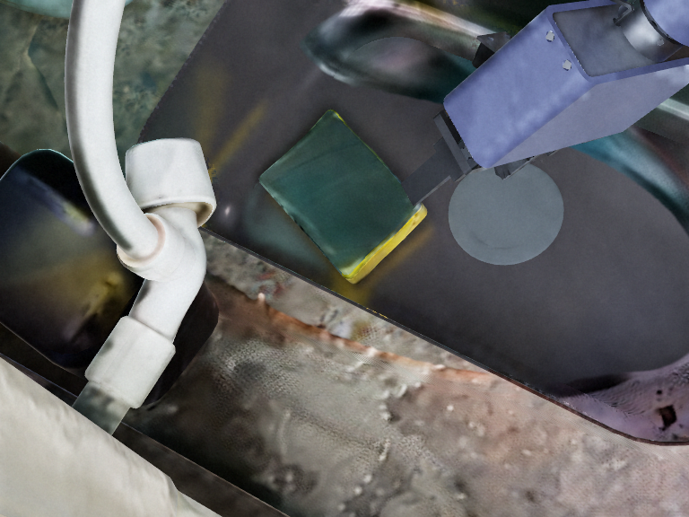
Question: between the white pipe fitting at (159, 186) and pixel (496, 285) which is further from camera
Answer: Looks like pixel (496, 285).

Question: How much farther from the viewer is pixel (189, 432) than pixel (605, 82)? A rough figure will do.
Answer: Depth difference is 0.14 m.

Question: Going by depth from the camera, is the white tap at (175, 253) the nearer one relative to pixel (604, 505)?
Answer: Yes

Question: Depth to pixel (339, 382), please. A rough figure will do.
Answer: About 0.73 m from the camera.

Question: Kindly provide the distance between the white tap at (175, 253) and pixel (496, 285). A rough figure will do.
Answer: roughly 0.35 m

